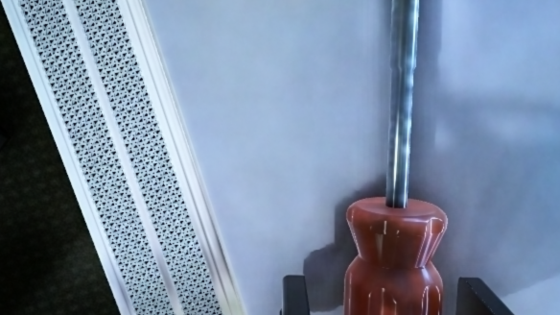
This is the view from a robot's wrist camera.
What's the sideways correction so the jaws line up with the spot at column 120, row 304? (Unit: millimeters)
Left by 146 mm

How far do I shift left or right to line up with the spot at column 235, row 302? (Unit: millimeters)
Left by 67 mm

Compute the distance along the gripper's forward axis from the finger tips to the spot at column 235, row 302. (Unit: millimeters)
173 mm

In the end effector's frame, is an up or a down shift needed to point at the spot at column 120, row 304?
Down

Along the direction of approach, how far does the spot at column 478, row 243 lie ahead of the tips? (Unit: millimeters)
11 mm

